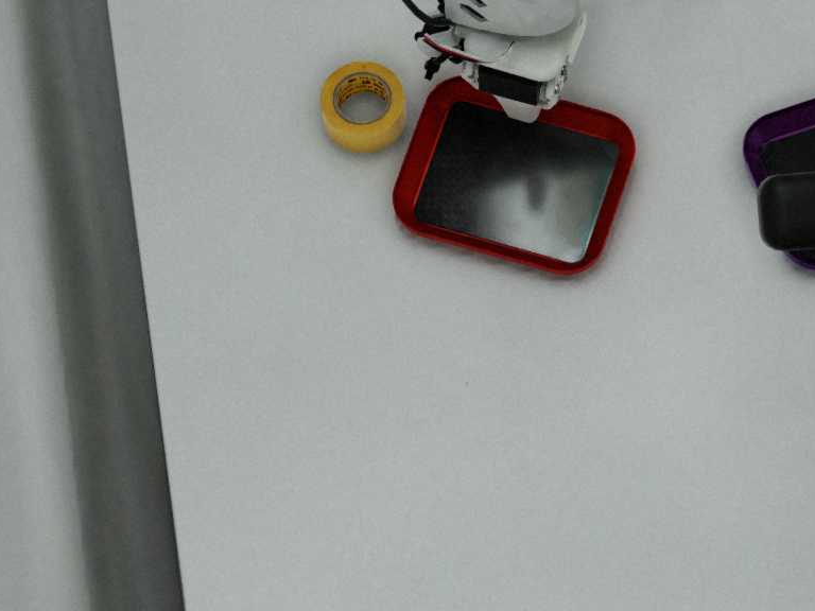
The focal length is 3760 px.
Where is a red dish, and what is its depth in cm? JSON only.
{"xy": [484, 174], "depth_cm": 184.5}
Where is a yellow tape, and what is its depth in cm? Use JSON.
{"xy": [389, 90], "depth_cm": 185.2}
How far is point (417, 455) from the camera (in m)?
1.787
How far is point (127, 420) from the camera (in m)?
2.238
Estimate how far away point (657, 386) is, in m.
1.798
